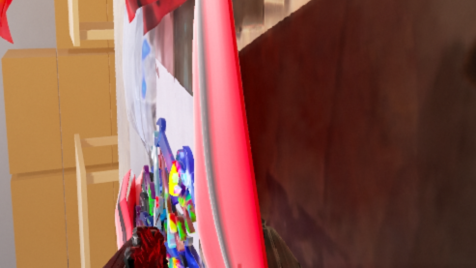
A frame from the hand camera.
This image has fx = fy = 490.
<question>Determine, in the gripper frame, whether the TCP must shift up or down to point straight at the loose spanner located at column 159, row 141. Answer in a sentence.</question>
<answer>Move the gripper down.</answer>
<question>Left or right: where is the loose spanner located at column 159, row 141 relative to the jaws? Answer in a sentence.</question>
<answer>It's left for the loose spanner located at column 159, row 141.</answer>
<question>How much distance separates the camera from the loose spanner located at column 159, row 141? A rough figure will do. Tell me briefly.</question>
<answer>Looks like 41 cm.</answer>
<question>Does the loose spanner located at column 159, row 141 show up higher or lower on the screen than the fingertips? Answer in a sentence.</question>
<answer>In the frame, the loose spanner located at column 159, row 141 appears higher than the fingertips.</answer>
